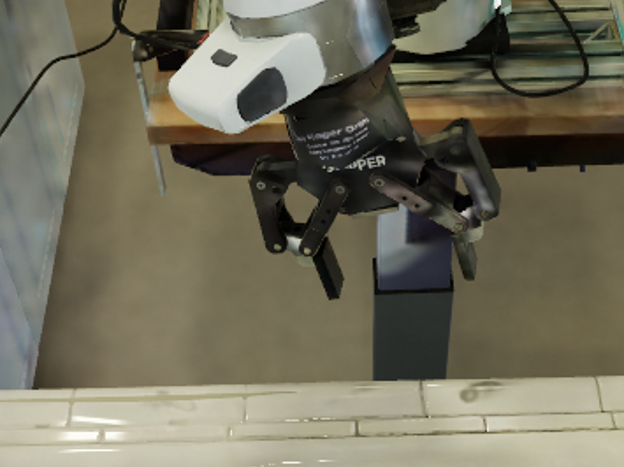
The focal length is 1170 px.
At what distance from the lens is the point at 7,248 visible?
6.226ft

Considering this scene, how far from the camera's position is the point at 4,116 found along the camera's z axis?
6.195ft

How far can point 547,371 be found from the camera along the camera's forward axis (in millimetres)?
2140

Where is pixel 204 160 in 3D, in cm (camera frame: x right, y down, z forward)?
(-11.8, -8.1, 128.7)

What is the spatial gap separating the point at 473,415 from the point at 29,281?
46.10 inches

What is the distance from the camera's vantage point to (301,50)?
0.62 metres

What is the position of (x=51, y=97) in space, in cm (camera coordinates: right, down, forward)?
(-49.4, -25.9, 221.2)

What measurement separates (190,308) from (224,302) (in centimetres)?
6.5

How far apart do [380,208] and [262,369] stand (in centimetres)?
146.6

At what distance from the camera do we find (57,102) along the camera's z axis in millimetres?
2253

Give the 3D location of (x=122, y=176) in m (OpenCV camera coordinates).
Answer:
(-0.404, -0.122, 2.491)

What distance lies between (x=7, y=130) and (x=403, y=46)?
90.2cm

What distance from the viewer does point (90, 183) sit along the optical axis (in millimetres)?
2481

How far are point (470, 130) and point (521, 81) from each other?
58.0cm

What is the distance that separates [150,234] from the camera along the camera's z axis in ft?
7.82

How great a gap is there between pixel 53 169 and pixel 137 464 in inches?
51.31

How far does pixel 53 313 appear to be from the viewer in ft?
7.43

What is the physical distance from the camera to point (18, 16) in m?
1.99
